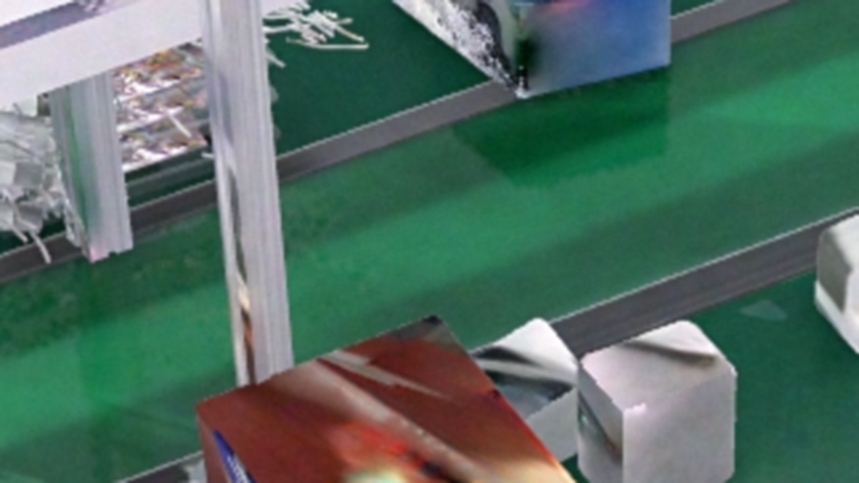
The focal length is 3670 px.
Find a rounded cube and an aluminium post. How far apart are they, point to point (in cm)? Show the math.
Rounded cube: at (645, 436), depth ~ 297.3 cm
Aluminium post: at (86, 192), depth ~ 330.5 cm
Offset across the image ~ 49.7 cm
Depth offset = 330.5 - 297.3 = 33.2 cm
Total distance = sqrt(offset across the image**2 + depth offset**2) = sqrt(49.7**2 + 33.2**2) = 59.8 cm
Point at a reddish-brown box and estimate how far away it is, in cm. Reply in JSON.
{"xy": [369, 460], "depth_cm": 292.7}
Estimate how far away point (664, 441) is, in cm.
298.6
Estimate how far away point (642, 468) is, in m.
2.995
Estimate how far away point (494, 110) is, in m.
3.466
